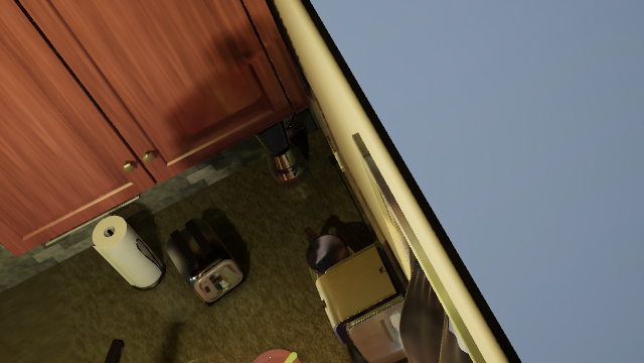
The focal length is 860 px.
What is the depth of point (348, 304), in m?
2.264
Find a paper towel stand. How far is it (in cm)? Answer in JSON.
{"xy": [164, 266], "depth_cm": 292.0}
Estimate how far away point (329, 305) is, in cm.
229.0
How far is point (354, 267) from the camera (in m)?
2.313
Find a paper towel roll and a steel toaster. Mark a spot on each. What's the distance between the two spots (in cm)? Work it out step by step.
Paper towel roll: pixel (134, 273), depth: about 281.5 cm
Steel toaster: pixel (210, 265), depth: about 267.3 cm
Gap in the image plane: about 27.3 cm
Depth gap = 281.5 - 267.3 = 14.2 cm
Total distance = sqrt(gap in the image plane^2 + depth gap^2) = sqrt(27.3^2 + 14.2^2) = 30.8 cm
